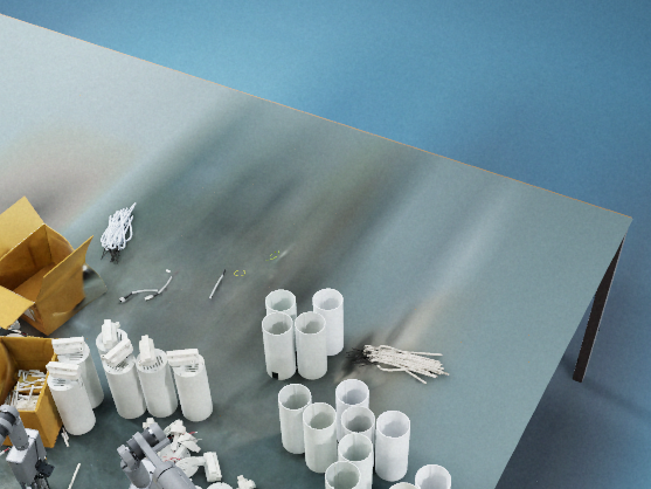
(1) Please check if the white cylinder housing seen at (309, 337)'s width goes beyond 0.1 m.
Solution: no
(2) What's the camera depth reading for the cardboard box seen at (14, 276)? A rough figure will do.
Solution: 2.9 m
